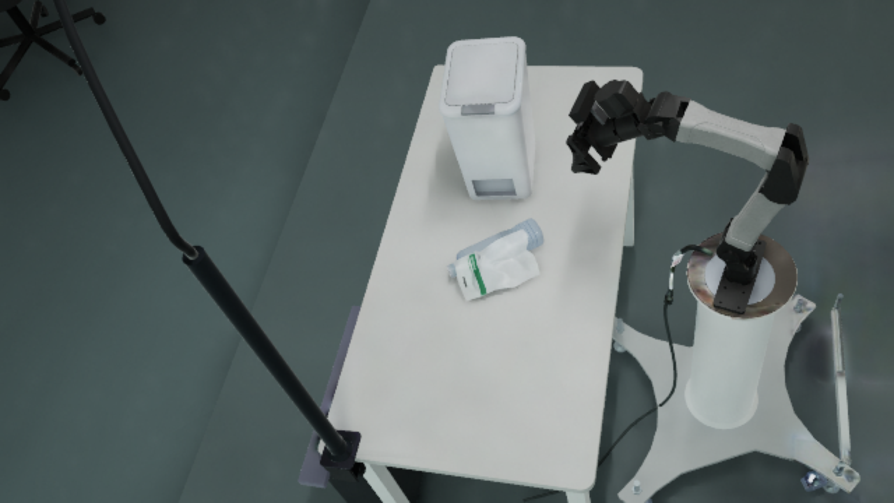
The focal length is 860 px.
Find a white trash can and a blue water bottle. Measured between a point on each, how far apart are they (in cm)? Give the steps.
White trash can: pixel (481, 126), depth ≈ 193.2 cm
Blue water bottle: pixel (534, 238), depth ≈ 203.1 cm
Gap in the image plane ≈ 28.2 cm
Depth gap = 203.1 - 193.2 = 9.9 cm
Distance = √(gap in the image plane² + depth gap²) = √(28.2² + 9.9²) = 29.9 cm
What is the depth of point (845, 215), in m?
2.832
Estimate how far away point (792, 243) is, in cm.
280.9
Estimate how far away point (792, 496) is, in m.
2.359
